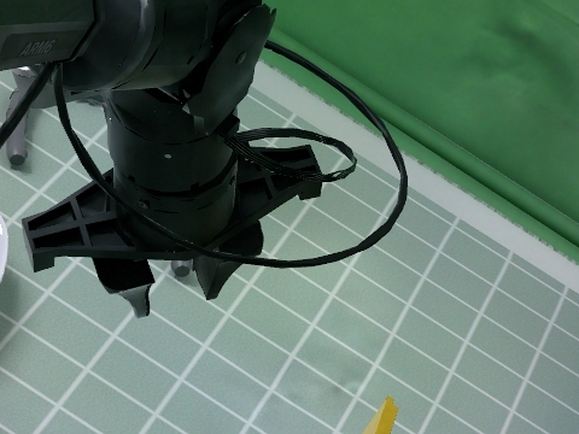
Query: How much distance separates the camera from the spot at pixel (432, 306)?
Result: 1.30 meters.
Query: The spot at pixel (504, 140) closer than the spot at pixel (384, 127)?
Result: No.
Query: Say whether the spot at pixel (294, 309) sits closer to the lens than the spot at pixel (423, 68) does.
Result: Yes.
